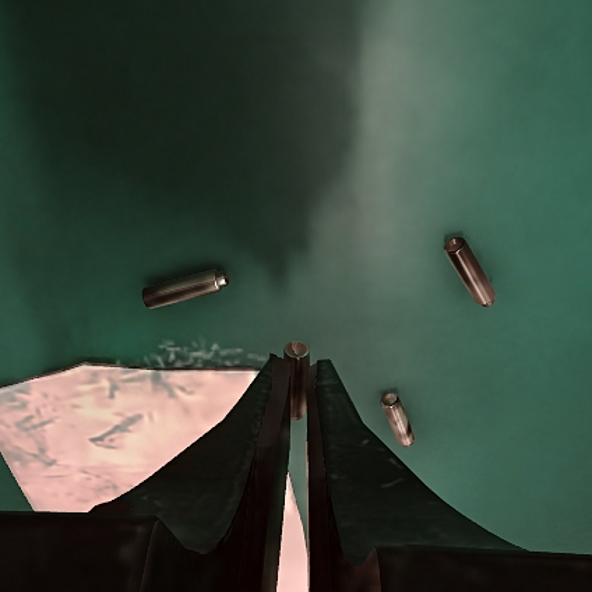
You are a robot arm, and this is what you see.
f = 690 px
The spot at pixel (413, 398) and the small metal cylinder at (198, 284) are 7.5 cm apart.
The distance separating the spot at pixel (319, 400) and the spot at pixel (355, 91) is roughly 6.3 cm.
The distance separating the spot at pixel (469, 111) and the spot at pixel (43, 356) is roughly 12.5 cm.
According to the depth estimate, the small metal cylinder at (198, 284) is 16.4 cm from the camera.
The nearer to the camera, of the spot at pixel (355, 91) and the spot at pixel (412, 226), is the spot at pixel (355, 91).
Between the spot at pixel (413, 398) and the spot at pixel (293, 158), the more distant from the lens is the spot at pixel (413, 398).
